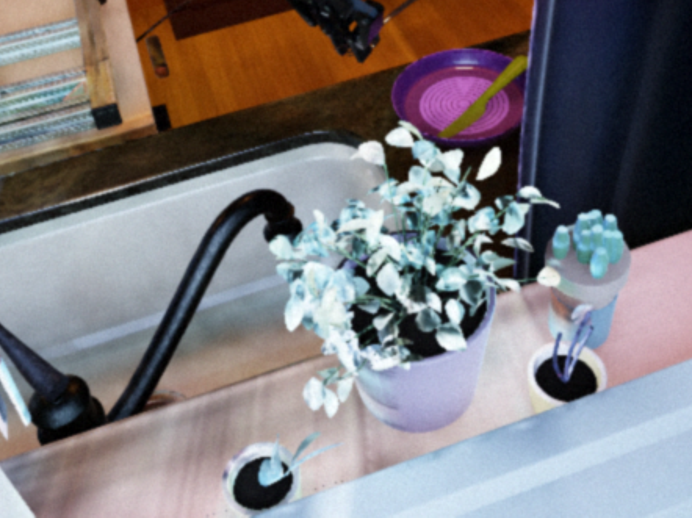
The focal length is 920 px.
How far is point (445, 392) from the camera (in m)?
0.524
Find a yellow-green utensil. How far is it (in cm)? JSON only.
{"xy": [467, 119], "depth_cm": 116.1}
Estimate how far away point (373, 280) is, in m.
0.546
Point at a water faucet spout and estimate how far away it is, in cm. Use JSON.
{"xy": [144, 382], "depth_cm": 72.0}
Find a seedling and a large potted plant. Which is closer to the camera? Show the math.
Seedling: at (548, 365), depth ≈ 56.2 cm
Large potted plant: at (403, 349), depth ≈ 48.5 cm
Depths: 48.5 < 56.2
Closer: large potted plant
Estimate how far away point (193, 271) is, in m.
0.721
